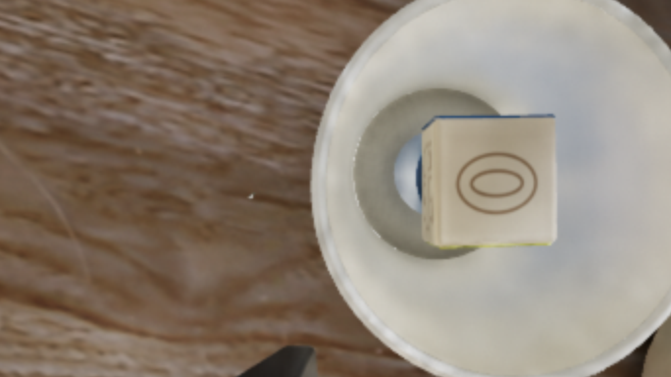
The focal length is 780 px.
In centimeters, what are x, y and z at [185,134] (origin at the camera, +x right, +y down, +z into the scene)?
(-5.1, -1.9, 27.3)

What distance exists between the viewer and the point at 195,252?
0.901ft

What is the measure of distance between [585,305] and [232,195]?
0.133 m

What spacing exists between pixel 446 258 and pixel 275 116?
0.253 ft

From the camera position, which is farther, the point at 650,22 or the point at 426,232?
the point at 650,22

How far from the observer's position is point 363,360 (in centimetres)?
27.8

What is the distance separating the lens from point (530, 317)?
19.8 cm

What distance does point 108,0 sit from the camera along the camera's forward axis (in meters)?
0.271

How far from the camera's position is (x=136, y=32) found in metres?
0.272

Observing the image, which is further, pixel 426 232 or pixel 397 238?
pixel 397 238

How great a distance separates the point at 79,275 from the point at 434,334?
0.467 ft

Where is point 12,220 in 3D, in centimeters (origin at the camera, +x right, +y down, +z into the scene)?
(-10.7, 1.0, 27.3)

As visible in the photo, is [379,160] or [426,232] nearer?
[426,232]

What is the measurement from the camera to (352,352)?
278 millimetres

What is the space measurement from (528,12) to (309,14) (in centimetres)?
11.2

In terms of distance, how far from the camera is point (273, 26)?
0.895 ft

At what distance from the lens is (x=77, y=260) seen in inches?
10.78
